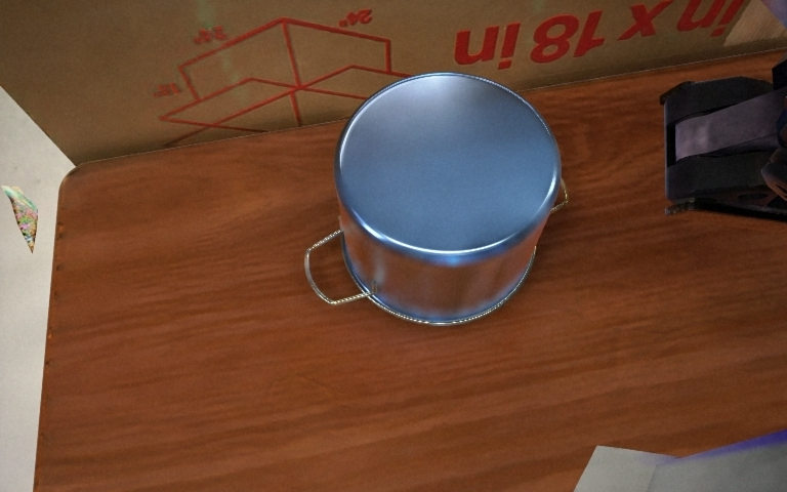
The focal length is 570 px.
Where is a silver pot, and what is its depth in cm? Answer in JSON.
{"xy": [459, 239], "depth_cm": 20.7}
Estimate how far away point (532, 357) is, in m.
0.258
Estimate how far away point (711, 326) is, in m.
0.262
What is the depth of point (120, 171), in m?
0.307
